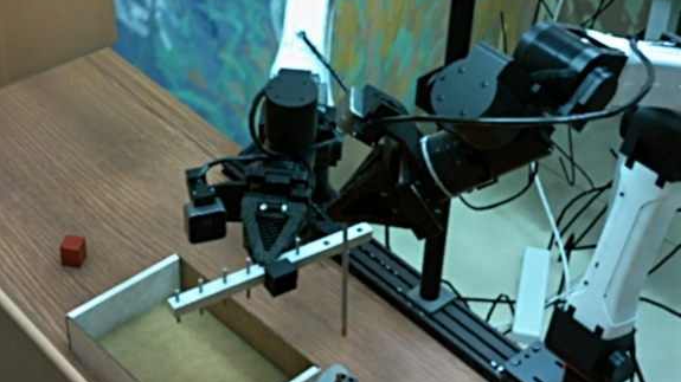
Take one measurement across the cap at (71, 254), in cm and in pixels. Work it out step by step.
True size ≈ 4.2 cm
Edges: (70, 267), (75, 236)
Apparent size = sqrt((75 - 70)^2 + (267 - 236)^2) = 31 px
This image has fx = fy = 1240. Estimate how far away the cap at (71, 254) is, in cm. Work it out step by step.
Distance = focal length * true size / apparent size = 1240 * 4.2 / 31 = 168.0 cm
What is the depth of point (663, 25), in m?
2.484
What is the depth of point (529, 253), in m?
2.775
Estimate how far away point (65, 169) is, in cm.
183.5
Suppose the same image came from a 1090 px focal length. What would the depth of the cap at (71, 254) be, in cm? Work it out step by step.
Distance = focal length * true size / apparent size = 1090 * 4.2 / 31 = 147.7 cm
